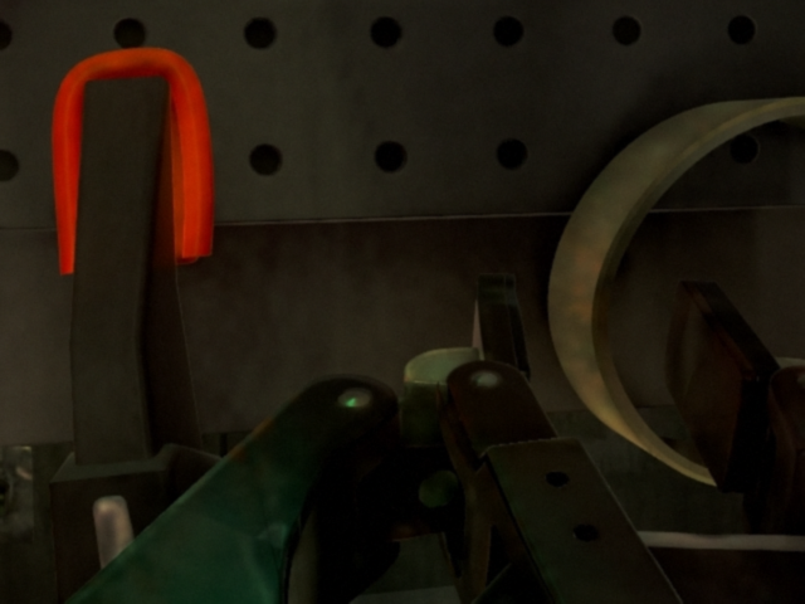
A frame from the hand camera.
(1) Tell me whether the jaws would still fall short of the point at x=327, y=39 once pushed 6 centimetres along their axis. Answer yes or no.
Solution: No.
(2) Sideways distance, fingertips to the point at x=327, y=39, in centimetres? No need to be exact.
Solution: Looks like 5 centimetres left.
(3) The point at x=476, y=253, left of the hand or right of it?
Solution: Left.
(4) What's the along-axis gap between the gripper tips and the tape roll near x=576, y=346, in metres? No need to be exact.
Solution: Roughly 0.01 metres.
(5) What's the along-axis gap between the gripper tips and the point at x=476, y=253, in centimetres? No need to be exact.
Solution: The point at x=476, y=253 is 3 centimetres ahead.
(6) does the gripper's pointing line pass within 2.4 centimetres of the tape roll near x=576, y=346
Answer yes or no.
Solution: Yes.
